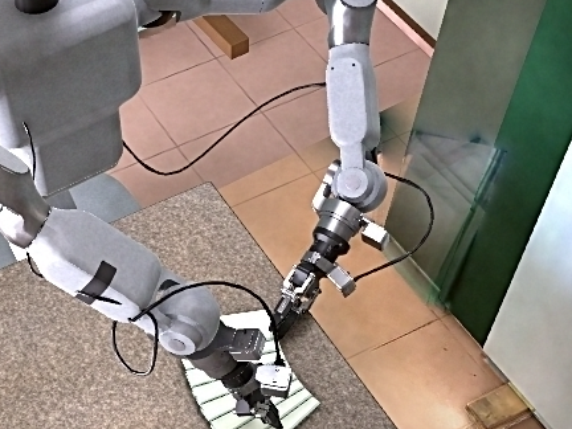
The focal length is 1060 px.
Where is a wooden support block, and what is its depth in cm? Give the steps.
Location: (505, 411)
Endpoints: (474, 421), (524, 396)
Size in pixels = sqrt((524 - 474)^2 + (421 - 396)^2) = 56 px
Real size ≈ 13.9 cm
Distance = focal length * real size / size in pixels = 1060 * 13.9 / 56 = 263.1 cm
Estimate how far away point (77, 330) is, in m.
1.842
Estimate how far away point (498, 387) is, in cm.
255.1
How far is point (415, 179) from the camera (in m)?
2.671
